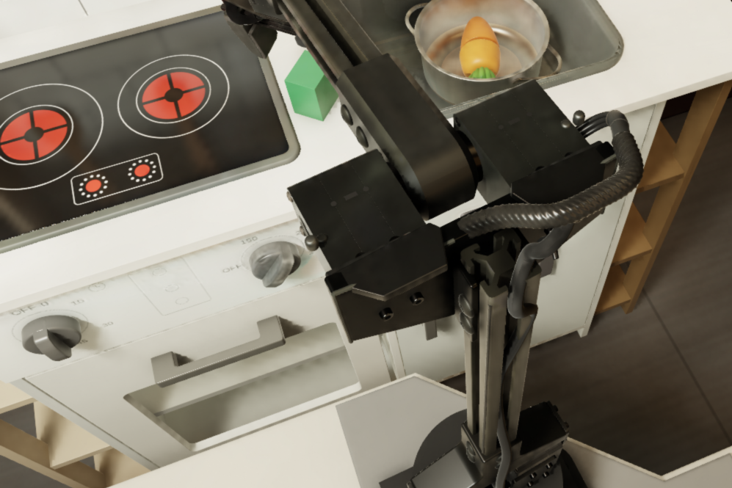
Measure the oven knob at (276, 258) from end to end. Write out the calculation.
Physical span ~ 4.2 cm
Endpoints: (256, 278), (293, 243)
Span in the image = sqrt((293 - 256)**2 + (278 - 243)**2) = 51 px
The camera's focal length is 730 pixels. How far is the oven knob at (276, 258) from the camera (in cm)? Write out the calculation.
Distance = focal length * physical span / span in the image = 730 * 4.2 / 51 = 60.1 cm
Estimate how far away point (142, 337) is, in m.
0.640
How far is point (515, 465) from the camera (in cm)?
43.3
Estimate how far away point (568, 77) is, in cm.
61.8
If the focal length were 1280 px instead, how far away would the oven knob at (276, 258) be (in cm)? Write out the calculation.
Distance = focal length * physical span / span in the image = 1280 * 4.2 / 51 = 105.4 cm
